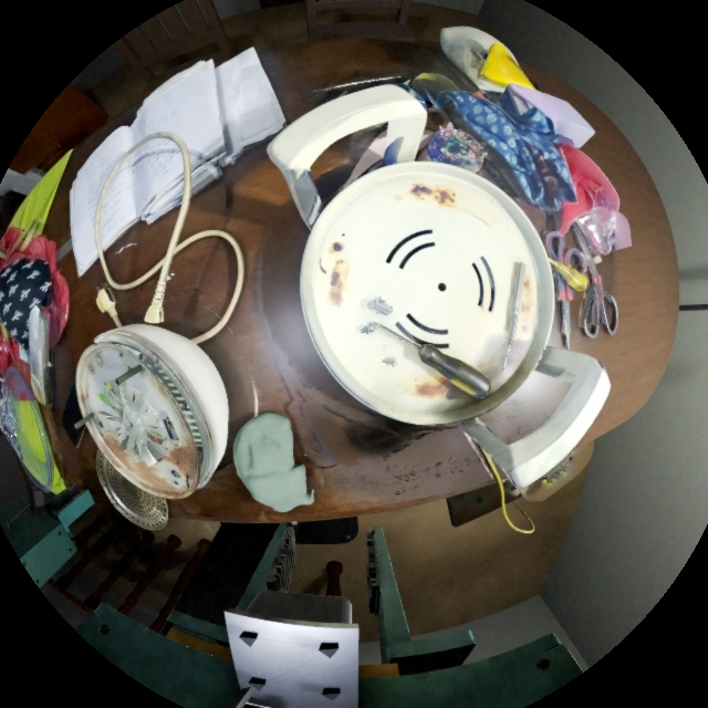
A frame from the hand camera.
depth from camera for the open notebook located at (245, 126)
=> 251 millimetres
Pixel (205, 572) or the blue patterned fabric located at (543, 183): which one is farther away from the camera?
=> pixel (205, 572)
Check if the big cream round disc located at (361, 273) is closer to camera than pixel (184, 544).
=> yes
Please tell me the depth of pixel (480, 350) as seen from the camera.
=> 279 millimetres
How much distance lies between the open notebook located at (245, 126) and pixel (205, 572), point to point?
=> 696 millimetres
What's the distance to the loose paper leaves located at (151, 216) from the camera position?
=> 264 millimetres
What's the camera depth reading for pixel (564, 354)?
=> 235 millimetres
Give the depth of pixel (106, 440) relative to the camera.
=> 218 millimetres
